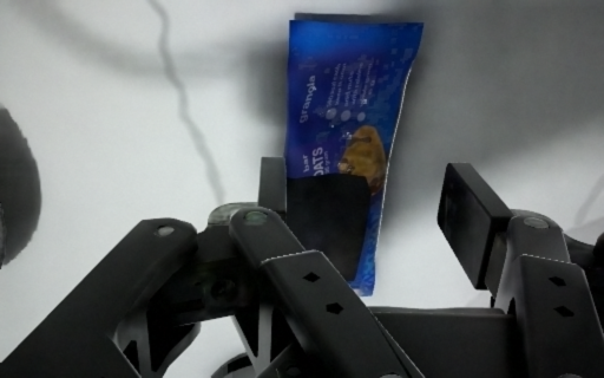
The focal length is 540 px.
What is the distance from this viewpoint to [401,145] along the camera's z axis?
235 millimetres

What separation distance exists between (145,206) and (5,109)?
0.07 m

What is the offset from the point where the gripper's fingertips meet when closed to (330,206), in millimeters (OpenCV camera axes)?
(-6, 9, 66)

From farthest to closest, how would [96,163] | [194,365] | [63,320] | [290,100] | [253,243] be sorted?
[194,365], [96,163], [290,100], [253,243], [63,320]

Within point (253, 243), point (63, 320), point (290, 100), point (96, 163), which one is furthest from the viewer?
point (96, 163)

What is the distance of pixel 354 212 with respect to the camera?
0.785 feet

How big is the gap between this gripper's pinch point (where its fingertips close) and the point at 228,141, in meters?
0.08

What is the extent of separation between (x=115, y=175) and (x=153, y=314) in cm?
13.4

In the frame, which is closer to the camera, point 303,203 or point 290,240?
point 290,240

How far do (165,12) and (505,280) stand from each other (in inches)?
5.94

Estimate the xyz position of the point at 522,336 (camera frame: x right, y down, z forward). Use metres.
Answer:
(0.035, 0.024, 0.087)

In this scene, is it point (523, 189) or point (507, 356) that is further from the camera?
point (523, 189)

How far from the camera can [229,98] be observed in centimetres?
21.9

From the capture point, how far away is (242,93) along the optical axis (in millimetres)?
218

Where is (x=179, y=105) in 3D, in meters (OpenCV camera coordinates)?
(-0.049, -0.034, 0.220)

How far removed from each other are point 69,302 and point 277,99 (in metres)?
0.14

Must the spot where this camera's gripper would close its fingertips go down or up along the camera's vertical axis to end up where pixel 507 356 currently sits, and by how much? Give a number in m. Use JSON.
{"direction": "down", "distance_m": 0.029}

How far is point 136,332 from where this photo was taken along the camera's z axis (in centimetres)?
9.6

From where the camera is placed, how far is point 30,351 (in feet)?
0.26

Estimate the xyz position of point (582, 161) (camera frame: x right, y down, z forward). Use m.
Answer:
(0.126, -0.012, 0.244)

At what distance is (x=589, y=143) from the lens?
0.24 meters

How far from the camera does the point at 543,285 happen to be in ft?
0.31

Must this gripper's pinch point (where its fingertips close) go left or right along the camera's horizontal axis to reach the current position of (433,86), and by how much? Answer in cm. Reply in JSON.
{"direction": "right", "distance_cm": 3.5}

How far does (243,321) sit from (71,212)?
0.511 ft

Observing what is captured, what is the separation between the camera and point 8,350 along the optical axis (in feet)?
0.97

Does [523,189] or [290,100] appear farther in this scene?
[523,189]

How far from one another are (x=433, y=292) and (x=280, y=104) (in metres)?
0.14
